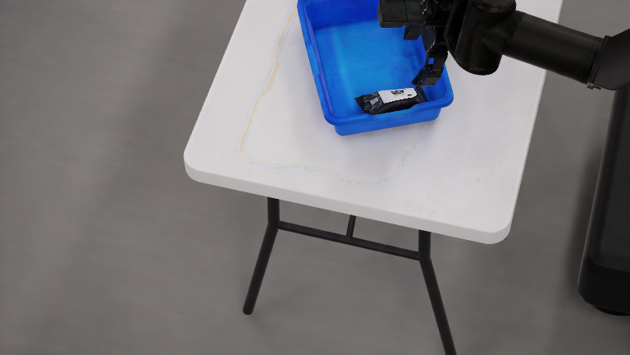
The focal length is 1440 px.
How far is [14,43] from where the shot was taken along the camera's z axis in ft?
12.422

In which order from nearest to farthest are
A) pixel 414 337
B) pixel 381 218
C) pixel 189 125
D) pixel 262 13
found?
pixel 381 218 → pixel 262 13 → pixel 414 337 → pixel 189 125

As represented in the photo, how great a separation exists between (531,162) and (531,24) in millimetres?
1308

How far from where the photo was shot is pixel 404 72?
8.910 ft

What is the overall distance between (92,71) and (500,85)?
1388 millimetres

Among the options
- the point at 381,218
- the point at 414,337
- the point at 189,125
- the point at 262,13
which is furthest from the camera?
the point at 189,125

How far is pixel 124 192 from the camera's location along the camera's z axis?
11.461 feet

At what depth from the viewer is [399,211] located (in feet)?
8.306

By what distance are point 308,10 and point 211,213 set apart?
2.780ft

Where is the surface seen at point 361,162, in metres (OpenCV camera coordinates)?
(0.084, -0.027, 2.597)

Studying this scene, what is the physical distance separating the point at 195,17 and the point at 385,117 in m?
1.376

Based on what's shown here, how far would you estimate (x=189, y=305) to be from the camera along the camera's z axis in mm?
3301

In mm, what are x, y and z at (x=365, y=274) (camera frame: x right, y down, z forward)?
(117, 224, 3342)

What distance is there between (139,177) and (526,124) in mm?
1205

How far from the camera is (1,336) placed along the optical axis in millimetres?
3262

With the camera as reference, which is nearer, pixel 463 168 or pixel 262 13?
pixel 463 168

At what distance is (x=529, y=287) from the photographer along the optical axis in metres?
3.313

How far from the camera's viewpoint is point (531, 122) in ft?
8.669

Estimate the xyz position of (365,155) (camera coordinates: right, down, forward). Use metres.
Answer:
(0.091, -0.039, 2.606)

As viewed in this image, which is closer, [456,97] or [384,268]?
[456,97]

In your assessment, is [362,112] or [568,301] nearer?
[362,112]

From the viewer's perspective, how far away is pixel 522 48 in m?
2.249

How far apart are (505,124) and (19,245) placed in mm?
1327
